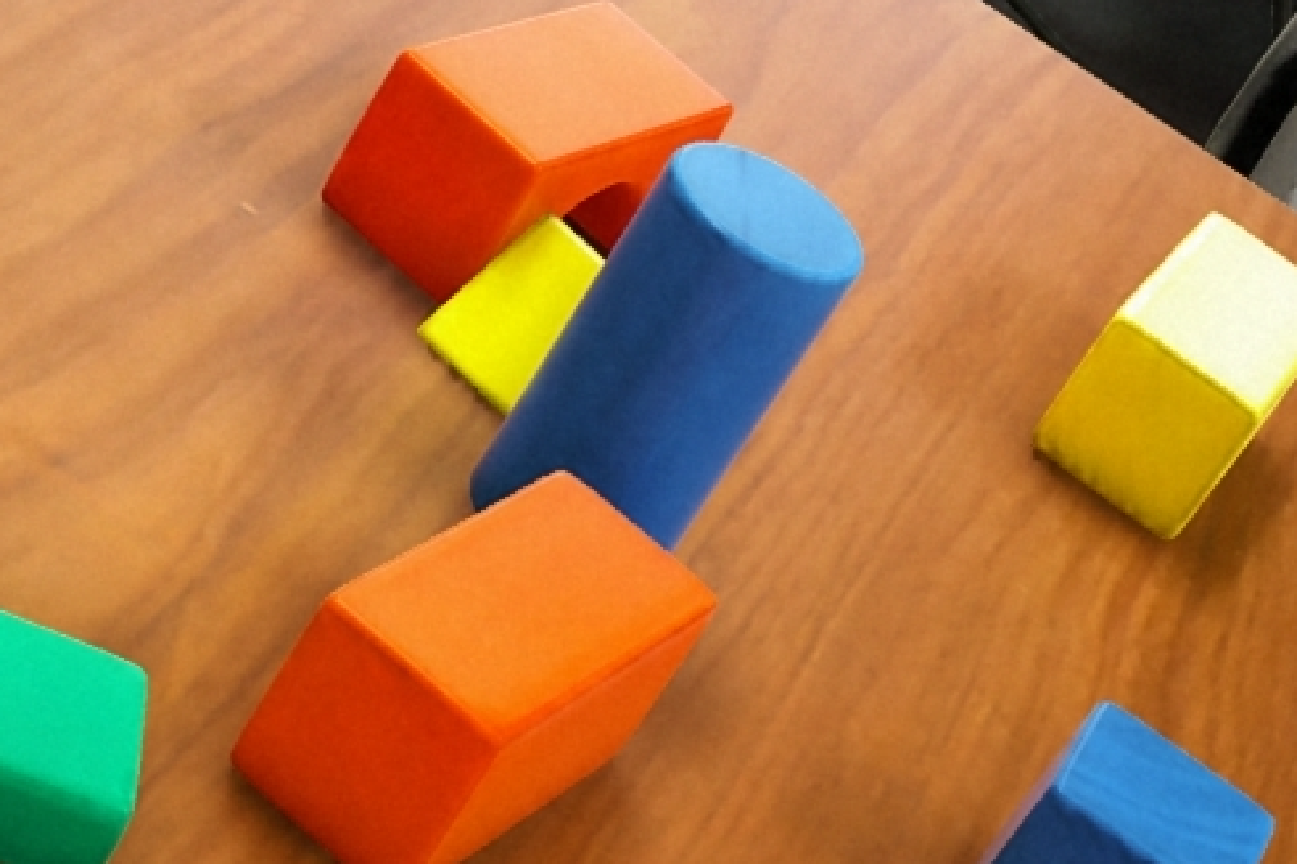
What's the as-the-crow-flies distance from the red-orange rectangular block at (x=413, y=762) to the red-orange arch block at (x=606, y=107)?
Answer: 166 millimeters
how far between the yellow rectangular block at (x=1195, y=344) and the blue cylinder block at (x=698, y=336)
Answer: 143 millimeters
Which one is more distant from the lens: the blue cylinder block at (x=698, y=336) or the yellow rectangular block at (x=1195, y=344)?
Answer: the yellow rectangular block
Check whether the width of the yellow rectangular block at (x=1195, y=344) is under 70 millimeters. Reply YES or NO.
Answer: YES
Camera-to-red-orange arch block at (x=606, y=107) range?
Answer: 632 millimeters
I'd like the distance from the camera to the red-orange rectangular block at (x=413, y=762).
Answer: 496 millimeters
